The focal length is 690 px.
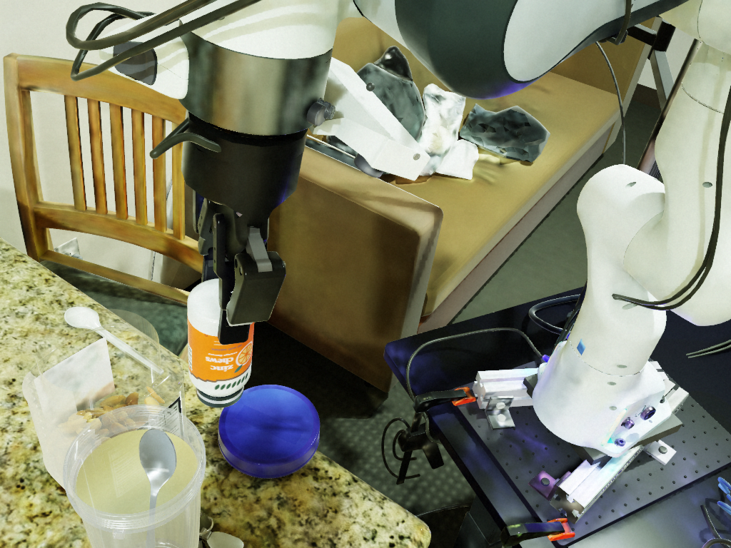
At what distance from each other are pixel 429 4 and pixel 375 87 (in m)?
1.885

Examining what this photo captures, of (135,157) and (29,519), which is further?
(135,157)

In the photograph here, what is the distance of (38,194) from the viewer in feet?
4.768

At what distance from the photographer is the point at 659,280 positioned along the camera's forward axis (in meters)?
0.808

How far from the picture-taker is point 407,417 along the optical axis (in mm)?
2066

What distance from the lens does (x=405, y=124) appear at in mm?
2214

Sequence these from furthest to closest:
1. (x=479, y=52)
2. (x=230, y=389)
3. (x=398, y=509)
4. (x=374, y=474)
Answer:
(x=374, y=474) > (x=398, y=509) > (x=230, y=389) > (x=479, y=52)

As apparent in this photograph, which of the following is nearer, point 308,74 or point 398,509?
point 308,74

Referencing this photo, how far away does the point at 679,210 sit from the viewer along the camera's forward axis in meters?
0.771

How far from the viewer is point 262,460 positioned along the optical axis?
2.405 feet

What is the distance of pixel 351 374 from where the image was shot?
7.115 ft

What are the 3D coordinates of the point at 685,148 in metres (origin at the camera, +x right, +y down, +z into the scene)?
(0.345, -0.136, 0.746)

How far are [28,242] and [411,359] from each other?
884mm

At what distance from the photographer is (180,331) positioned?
4.516 feet

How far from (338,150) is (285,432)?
126.4cm

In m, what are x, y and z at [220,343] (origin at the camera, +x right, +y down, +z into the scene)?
(-0.108, 0.052, 0.514)

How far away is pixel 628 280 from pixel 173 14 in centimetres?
74.1

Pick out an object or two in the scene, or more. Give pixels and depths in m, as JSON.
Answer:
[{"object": "metal spoon", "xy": [157, 462], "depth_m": 0.598}]
